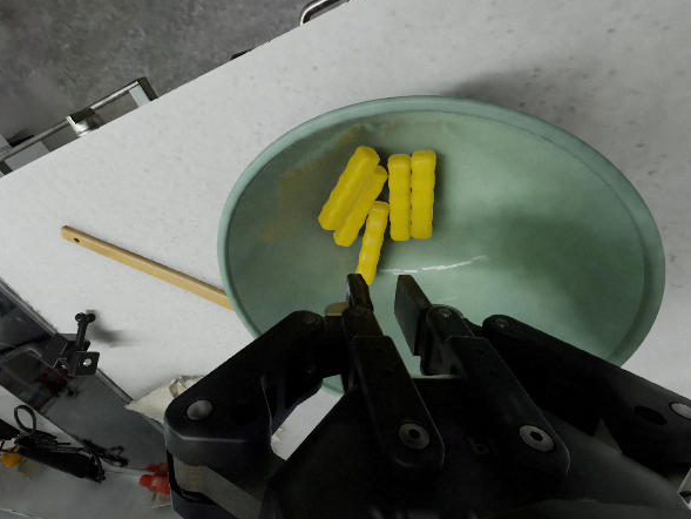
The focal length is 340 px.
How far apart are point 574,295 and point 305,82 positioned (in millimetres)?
165

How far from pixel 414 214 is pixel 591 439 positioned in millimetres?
128

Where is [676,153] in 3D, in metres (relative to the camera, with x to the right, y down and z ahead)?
(0.155, -0.051, 0.166)

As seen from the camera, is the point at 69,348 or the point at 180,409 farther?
the point at 69,348

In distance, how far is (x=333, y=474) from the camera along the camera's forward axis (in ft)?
0.228

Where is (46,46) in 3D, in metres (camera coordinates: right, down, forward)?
(-1.033, -0.737, 1.093)

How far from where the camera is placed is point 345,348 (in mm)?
122

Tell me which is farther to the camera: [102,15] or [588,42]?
[102,15]

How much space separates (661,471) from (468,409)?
0.042 metres

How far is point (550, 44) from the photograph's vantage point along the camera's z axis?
148 millimetres

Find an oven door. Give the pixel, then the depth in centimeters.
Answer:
(134, 87), 48.9 centimeters

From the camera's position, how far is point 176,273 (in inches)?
11.59

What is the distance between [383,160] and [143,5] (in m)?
1.219

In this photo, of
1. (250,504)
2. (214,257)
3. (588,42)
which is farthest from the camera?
(214,257)

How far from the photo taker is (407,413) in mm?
76

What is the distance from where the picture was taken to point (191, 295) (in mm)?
316

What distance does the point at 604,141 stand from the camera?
6.65 inches

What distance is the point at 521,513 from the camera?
40 millimetres
